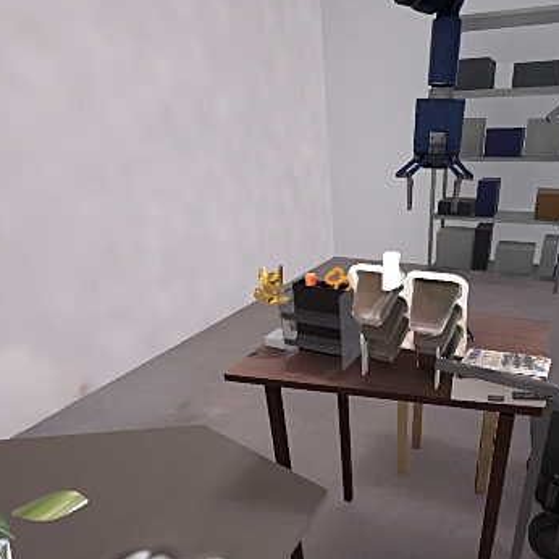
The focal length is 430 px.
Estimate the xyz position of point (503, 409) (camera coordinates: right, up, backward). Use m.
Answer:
(0.382, -0.220, -0.636)

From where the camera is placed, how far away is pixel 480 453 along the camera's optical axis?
1.221 meters

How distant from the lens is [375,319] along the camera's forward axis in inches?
27.84

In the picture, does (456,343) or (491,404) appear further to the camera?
(456,343)

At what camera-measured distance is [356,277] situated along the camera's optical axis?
79.4 centimetres

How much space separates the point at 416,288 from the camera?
70.0 cm

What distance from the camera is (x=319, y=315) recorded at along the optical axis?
2.829 ft

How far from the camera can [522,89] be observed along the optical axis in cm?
282.8

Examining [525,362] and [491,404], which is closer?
[491,404]

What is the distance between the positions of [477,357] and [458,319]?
103mm

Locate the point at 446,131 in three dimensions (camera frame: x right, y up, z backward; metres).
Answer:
(0.297, 0.243, -0.745)

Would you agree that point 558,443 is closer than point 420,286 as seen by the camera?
No

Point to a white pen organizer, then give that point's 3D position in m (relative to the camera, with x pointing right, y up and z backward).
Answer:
(401, 299), at (0.236, -0.043, -0.775)

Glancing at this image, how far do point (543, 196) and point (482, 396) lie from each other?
113.18 inches

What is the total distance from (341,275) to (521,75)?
284.5 cm

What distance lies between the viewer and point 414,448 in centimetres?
154.3

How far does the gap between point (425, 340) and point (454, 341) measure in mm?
92

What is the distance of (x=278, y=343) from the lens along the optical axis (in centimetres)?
94.1
